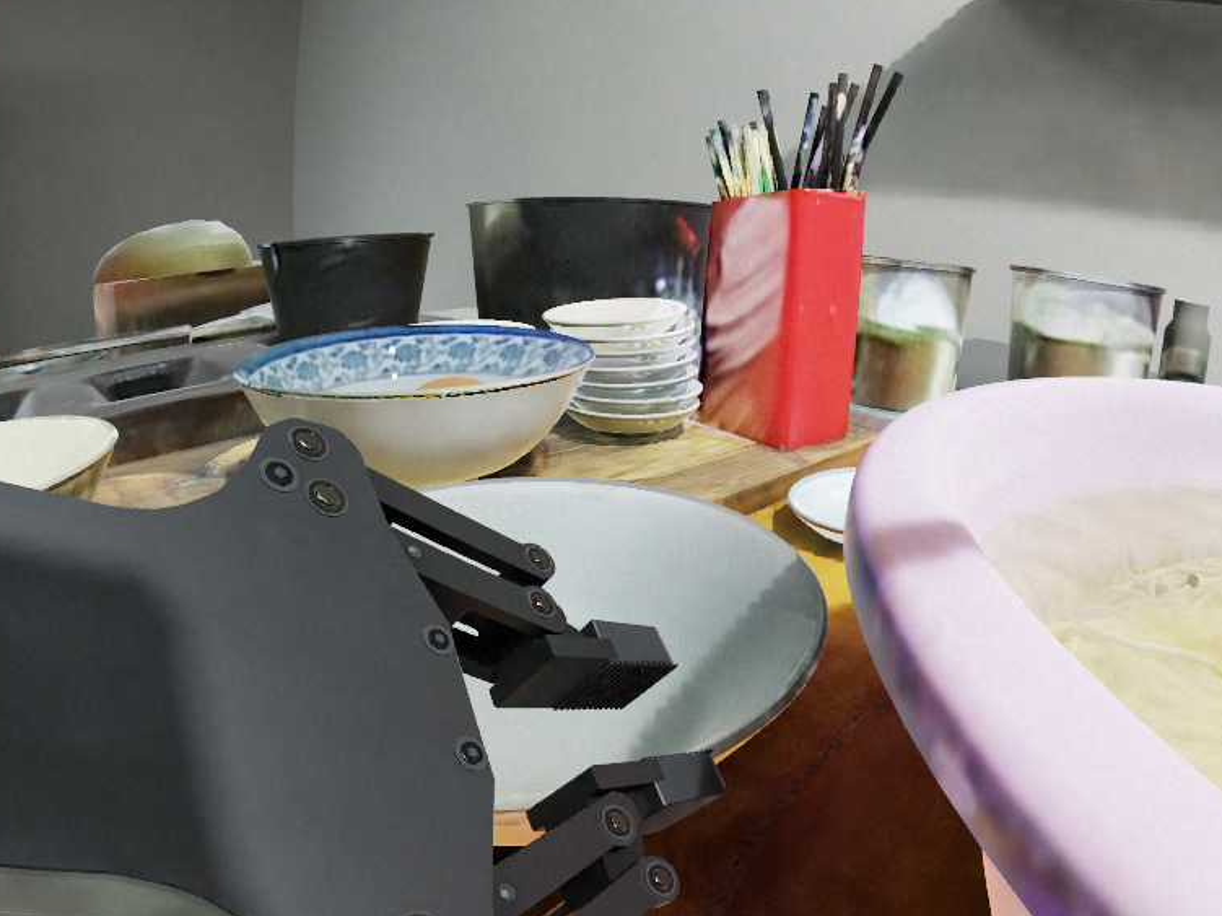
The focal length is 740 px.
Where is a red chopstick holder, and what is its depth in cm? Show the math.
Position in the image: (744, 366)
Edges: (769, 445), (790, 190)
Span in the image = √((790 - 769)² + (445 - 190)²) = 256 px
Physical span ≈ 16.5 cm
Distance from the camera = focal length × physical span / span in the image = 740 × 16.5 / 256 = 47.7 cm
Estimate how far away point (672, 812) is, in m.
0.112
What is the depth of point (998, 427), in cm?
18.5
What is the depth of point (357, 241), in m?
0.639
